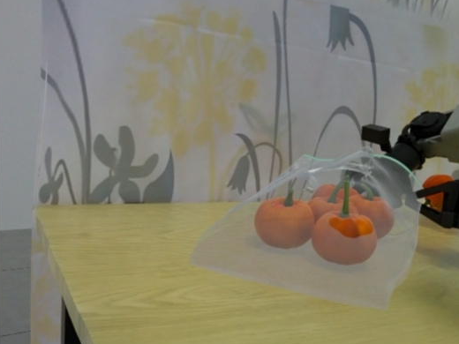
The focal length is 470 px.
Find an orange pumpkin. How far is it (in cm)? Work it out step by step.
Location: (344, 228)
Edge pixels: (331, 226), (373, 228)
Size in pixels = sqrt((373 - 331)^2 + (228 - 226)^2) = 42 px
Actual size ≈ 5.4 cm
Distance = focal length * actual size / size in pixels = 470 * 5.4 / 42 = 60.4 cm
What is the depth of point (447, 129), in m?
0.804
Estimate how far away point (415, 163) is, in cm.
84.1
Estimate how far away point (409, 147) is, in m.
0.840
